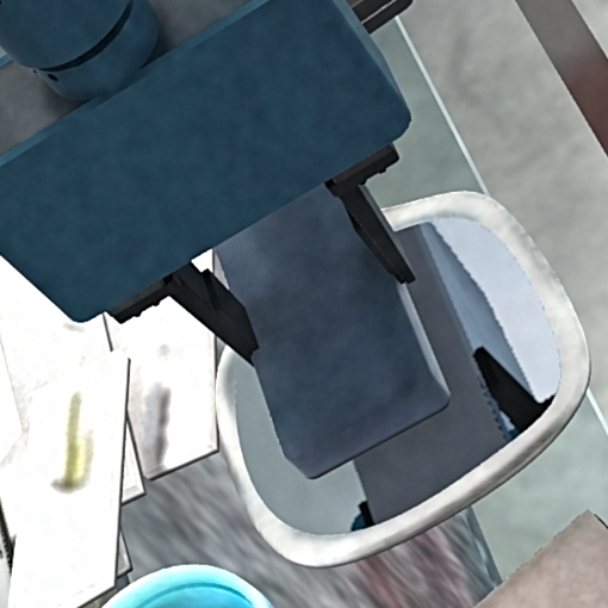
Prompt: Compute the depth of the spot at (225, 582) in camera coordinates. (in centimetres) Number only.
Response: 67.1

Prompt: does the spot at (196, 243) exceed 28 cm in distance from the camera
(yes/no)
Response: Yes.

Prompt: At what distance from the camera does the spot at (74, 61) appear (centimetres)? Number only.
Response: 56.9

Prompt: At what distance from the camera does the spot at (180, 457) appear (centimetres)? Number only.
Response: 76.9

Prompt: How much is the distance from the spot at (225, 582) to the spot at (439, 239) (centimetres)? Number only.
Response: 18.1

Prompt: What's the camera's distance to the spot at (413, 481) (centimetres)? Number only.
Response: 70.9

